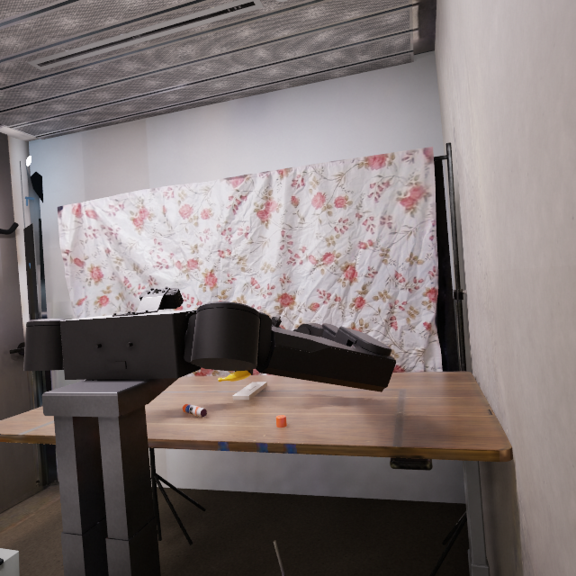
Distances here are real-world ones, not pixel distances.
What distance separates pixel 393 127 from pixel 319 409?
5.869 feet

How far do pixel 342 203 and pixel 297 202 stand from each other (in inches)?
7.27

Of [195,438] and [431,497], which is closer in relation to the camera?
[195,438]

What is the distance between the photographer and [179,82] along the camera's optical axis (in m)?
2.407

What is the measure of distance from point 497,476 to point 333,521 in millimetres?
1334

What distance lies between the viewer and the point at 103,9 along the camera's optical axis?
1.757 m

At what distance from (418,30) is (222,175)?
132.4 cm

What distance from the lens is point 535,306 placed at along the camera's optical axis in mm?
592

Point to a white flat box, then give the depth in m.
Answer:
(248, 391), 1.468 m

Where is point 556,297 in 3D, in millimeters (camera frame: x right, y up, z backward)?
(309, -11, -494)

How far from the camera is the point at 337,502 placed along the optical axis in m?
2.408

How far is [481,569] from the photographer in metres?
1.229

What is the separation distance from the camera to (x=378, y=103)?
2.439m

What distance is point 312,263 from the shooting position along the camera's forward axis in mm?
1728

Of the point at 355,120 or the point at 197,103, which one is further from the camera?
the point at 197,103

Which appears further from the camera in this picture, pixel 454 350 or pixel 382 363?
pixel 454 350

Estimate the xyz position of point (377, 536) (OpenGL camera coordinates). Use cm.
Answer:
(42.9, -119.1, -205.8)

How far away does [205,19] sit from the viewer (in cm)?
186.8
